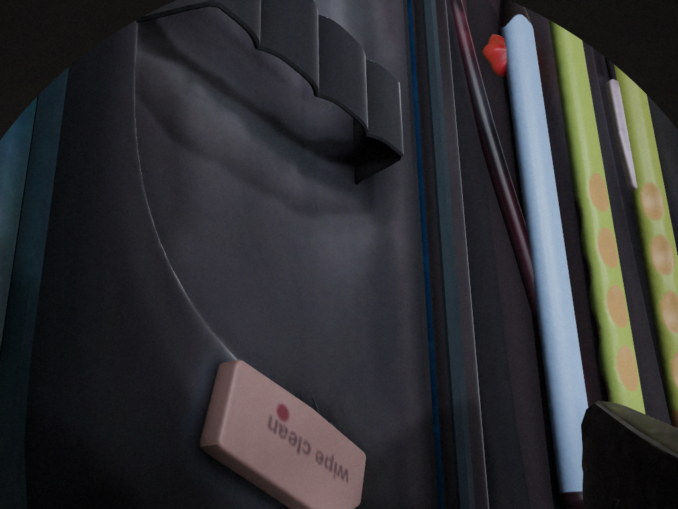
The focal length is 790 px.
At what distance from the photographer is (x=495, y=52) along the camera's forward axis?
18.7 centimetres

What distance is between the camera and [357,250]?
0.512 ft

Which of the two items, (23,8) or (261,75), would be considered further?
(261,75)

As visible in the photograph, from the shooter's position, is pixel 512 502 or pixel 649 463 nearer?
pixel 649 463

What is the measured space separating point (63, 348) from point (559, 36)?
150 mm

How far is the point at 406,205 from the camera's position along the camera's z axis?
0.541 feet

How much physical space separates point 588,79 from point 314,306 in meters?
0.09

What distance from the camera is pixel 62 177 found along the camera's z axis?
94 mm

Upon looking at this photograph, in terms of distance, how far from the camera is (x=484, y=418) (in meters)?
0.15

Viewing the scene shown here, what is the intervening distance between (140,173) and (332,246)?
54 millimetres

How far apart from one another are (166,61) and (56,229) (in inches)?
1.85

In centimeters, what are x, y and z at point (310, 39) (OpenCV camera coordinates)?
(-0.5, -3.5, 13.0)

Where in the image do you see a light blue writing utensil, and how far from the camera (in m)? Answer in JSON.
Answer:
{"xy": [539, 168], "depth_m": 0.174}

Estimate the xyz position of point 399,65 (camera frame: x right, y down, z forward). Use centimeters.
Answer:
(1.4, -4.3, 17.8)

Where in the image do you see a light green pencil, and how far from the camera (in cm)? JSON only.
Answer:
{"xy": [602, 275], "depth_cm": 17.0}

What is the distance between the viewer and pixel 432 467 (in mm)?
145

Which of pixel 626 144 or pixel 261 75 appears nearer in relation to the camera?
pixel 261 75

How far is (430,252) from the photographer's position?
0.16m

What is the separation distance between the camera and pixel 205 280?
125 millimetres
